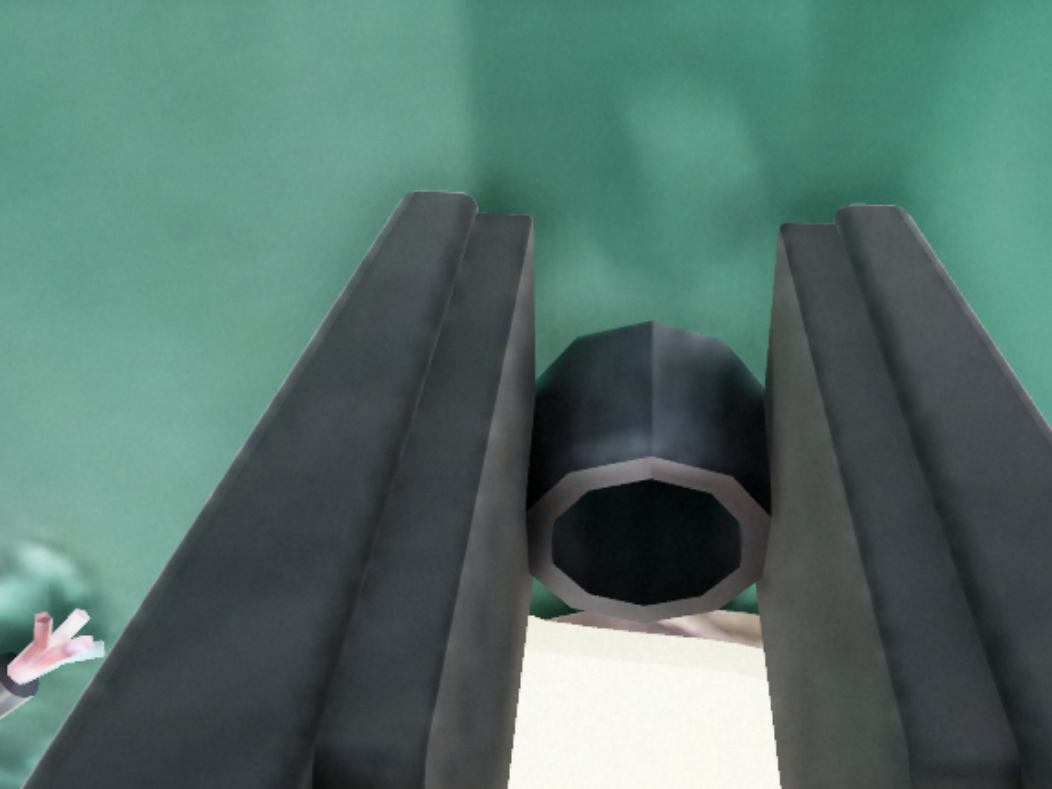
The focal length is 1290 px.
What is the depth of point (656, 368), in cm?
7.1
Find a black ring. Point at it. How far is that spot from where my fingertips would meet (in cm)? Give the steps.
Where the fingertips would meet: pixel (650, 390), depth ≈ 7.6 cm
Black ring: pixel (687, 452), depth ≈ 6.7 cm
Ahead = object depth - fingertip depth = 6.7 - 7.6 = -0.9 cm
Right of the fingertips ≈ 0.2 cm
Down from the fingertips ≈ 0.3 cm
Distance = √(ahead² + right² + down²) = √((-0.9)² + 0.2² + 0.3²) = 1.0 cm
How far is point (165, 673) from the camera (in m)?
0.036
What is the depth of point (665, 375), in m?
0.071
